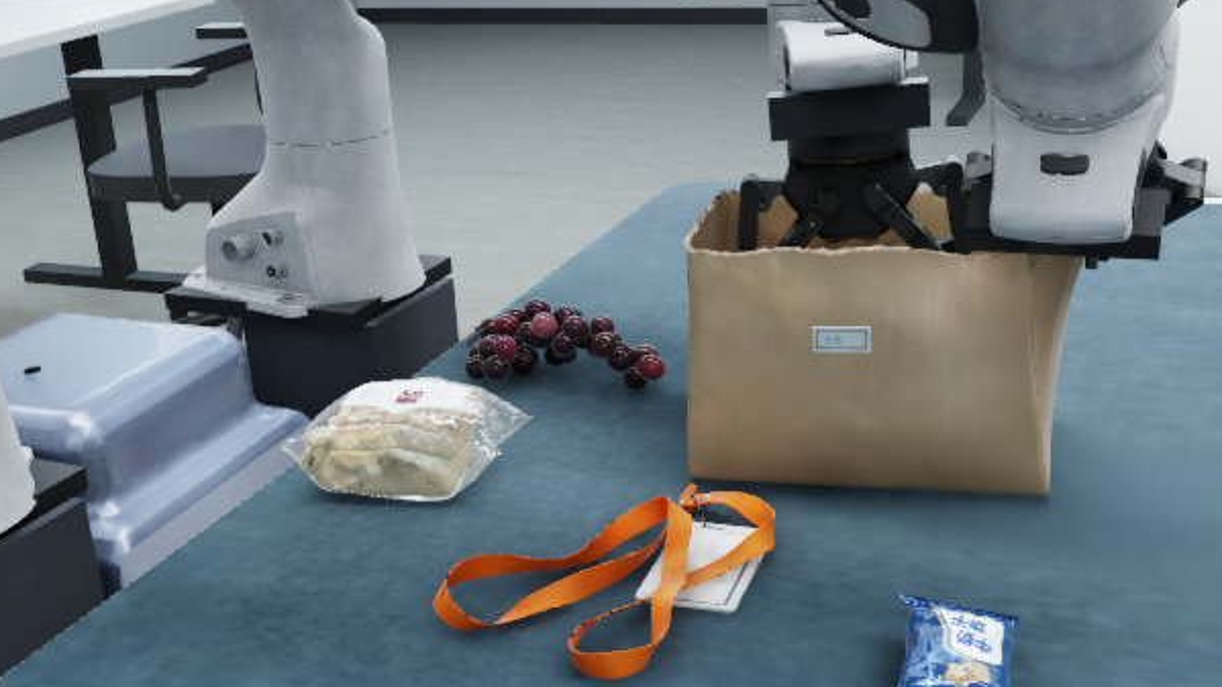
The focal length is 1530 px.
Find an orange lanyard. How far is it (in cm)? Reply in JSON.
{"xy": [751, 504], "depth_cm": 92.1}
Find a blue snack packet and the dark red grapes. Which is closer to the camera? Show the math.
Blue snack packet: pixel (968, 655), depth ≈ 72.2 cm
Dark red grapes: pixel (506, 335), depth ≈ 116.5 cm
Comparison: 72.2 < 116.5
Answer: blue snack packet
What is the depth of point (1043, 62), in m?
0.67
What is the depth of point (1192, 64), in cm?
249.1
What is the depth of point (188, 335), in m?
1.22
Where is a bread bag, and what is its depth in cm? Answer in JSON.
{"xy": [360, 433], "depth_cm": 97.2}
